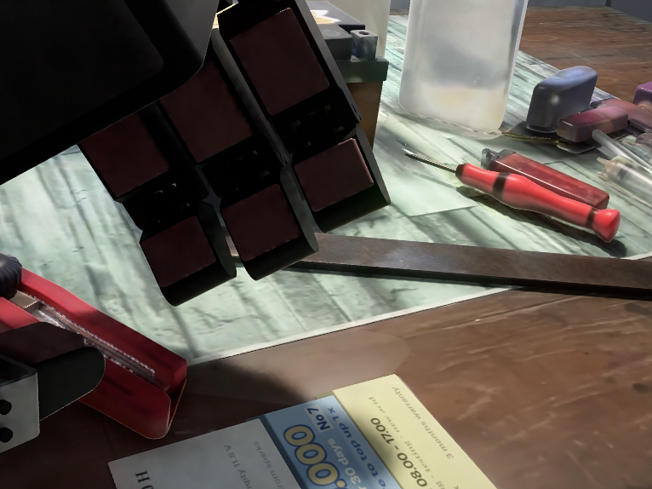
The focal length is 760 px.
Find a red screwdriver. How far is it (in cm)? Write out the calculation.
Pixel: (502, 186)
Opposite edges: (407, 153), (618, 228)
Apparent size = sqrt((618 - 407)^2 + (228 - 153)^2) = 224 px
Physical size ≈ 13.1 cm
Distance from the camera = focal length * physical size / apparent size = 760 * 13.1 / 224 = 44.4 cm
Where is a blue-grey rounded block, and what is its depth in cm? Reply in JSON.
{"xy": [578, 88], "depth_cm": 56.3}
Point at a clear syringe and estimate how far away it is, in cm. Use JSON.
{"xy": [635, 176], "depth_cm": 46.1}
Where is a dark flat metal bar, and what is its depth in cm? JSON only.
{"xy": [634, 276], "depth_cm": 37.7}
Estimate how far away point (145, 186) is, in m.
0.282
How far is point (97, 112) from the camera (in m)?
0.095
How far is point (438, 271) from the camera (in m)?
0.361
